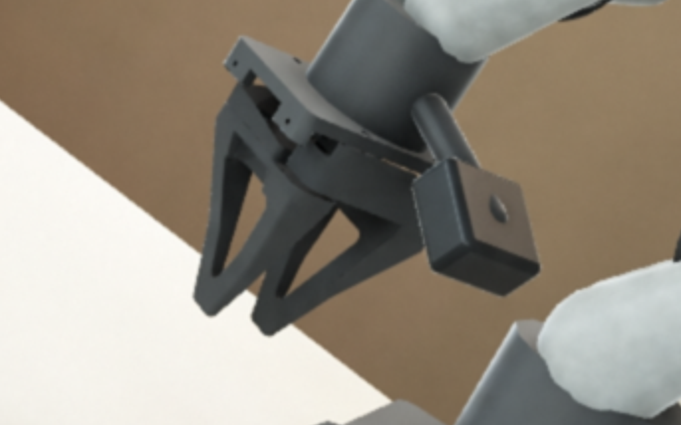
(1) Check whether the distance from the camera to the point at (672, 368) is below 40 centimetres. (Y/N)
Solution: N
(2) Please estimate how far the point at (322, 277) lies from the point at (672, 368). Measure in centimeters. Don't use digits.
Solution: forty-six centimetres
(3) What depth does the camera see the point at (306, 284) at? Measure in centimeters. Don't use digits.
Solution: one hundred thirty-one centimetres
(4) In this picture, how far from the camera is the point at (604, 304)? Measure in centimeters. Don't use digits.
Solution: eighty-seven centimetres
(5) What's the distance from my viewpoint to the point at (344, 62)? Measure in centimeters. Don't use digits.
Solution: one hundred twenty-seven centimetres
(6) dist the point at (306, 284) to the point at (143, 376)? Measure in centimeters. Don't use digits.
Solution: nineteen centimetres
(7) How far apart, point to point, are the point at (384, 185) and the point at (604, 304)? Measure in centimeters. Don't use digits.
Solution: forty-one centimetres
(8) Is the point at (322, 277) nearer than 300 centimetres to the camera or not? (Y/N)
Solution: Y
